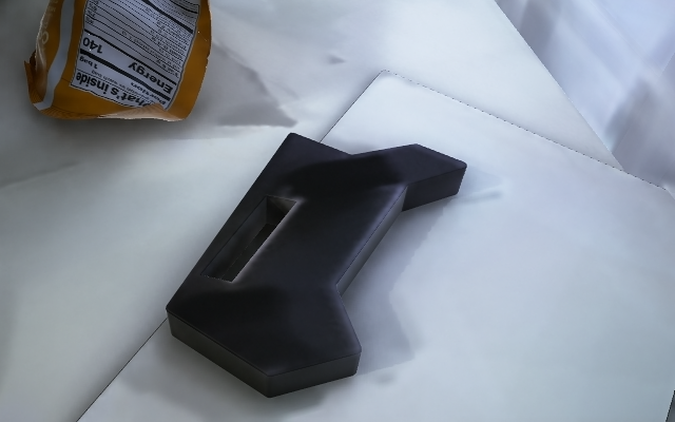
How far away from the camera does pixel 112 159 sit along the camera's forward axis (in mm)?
344

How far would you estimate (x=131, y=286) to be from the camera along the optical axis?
0.298m

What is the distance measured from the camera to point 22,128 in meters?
0.352

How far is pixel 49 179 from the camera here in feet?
1.088

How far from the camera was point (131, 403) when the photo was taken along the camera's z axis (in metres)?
0.259

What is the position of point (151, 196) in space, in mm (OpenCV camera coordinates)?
(-92, -7, 331)

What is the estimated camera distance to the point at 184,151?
1.154 ft

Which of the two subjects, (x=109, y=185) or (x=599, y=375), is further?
(x=109, y=185)

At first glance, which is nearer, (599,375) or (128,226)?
(599,375)

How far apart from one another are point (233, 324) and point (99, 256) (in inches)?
3.37

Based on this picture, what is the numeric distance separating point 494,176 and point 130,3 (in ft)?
0.694

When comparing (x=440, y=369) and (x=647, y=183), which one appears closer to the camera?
(x=440, y=369)

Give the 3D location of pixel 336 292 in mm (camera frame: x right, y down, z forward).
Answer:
(0, 34, 274)

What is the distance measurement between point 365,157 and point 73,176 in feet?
0.482

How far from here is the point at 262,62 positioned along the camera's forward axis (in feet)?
1.323

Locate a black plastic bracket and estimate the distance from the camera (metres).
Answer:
(304, 283), 0.275 metres

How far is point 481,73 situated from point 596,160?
0.092m

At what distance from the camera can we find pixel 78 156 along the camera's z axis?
0.343 m
